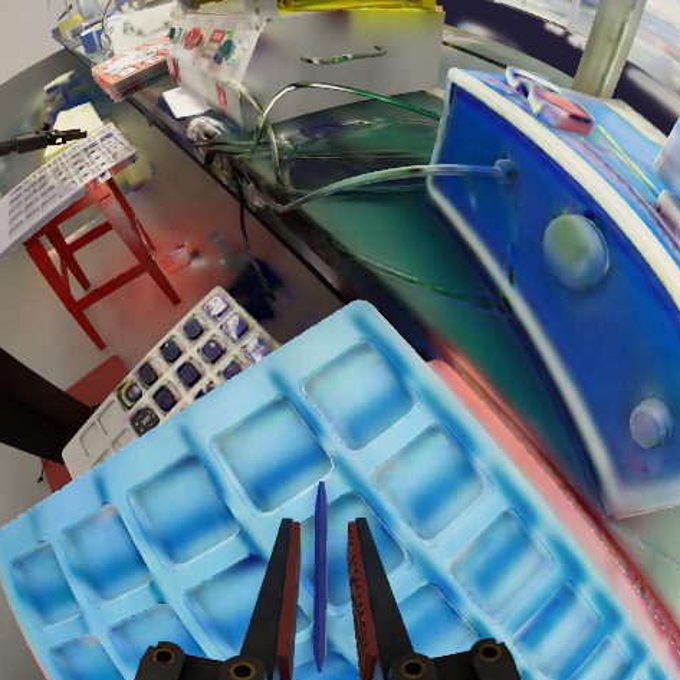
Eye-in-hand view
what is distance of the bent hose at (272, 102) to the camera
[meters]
0.289 meters.
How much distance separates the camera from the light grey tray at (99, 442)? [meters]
0.522 meters.
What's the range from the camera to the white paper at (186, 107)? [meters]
0.422 meters.
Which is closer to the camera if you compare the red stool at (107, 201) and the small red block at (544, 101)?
The small red block.
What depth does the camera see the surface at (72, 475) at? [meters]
0.479 meters.
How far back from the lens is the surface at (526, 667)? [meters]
0.119 meters.
